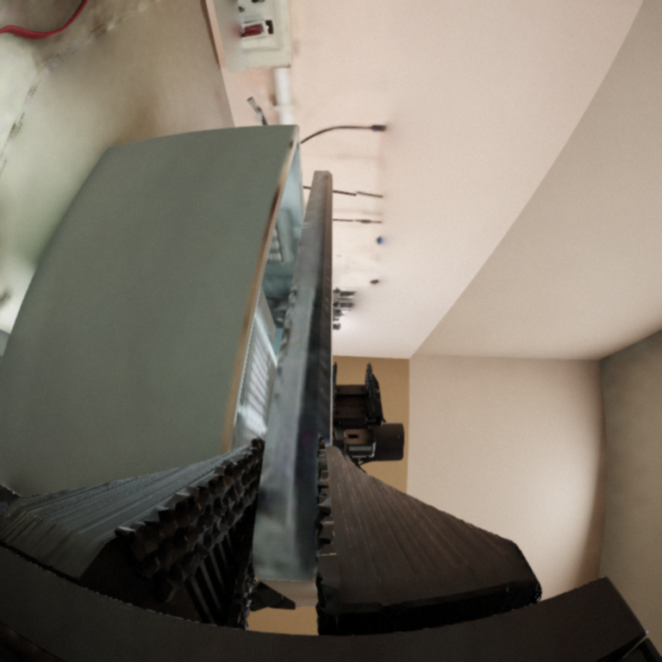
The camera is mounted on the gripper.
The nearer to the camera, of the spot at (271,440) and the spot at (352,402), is the spot at (271,440).
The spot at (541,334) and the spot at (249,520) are one hundred seventy-three centimetres apart.
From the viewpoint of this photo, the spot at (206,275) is fifteen centimetres away.
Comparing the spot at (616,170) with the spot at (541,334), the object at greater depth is the spot at (541,334).
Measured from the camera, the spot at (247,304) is fourteen centimetres away.
